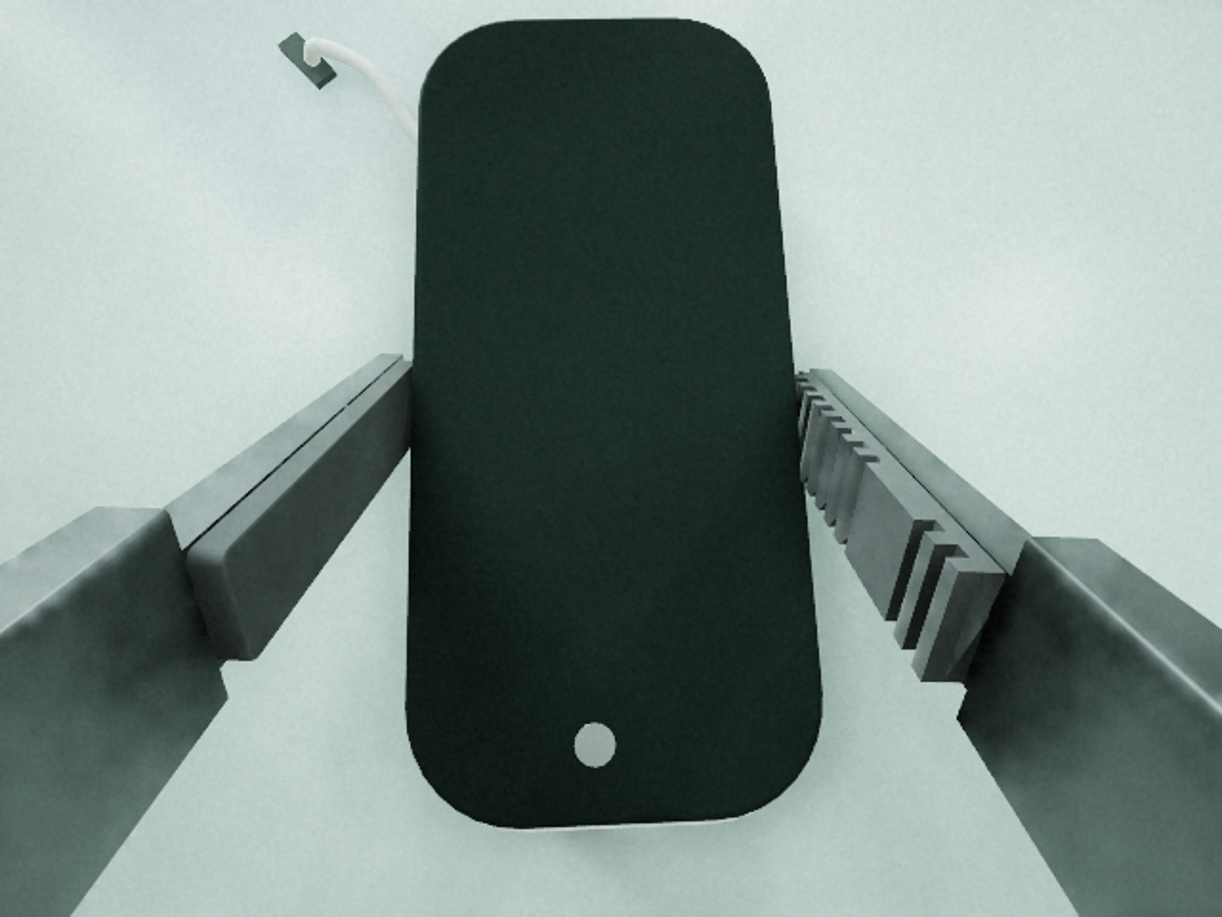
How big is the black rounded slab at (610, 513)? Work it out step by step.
True size ≈ 12.4 cm
Edges: (601, 19), (616, 826)
Size in pixels = √((616 - 601)² + (826 - 19)²) = 807 px
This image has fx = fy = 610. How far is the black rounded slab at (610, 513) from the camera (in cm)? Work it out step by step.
Distance = focal length × true size / size in pixels = 610 × 12.4 / 807 = 9.4 cm
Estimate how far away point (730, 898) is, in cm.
10.5
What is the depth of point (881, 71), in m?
0.13
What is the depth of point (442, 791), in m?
0.08
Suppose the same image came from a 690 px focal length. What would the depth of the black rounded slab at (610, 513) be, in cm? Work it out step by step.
Distance = focal length × true size / size in pixels = 690 × 12.4 / 807 = 10.6 cm
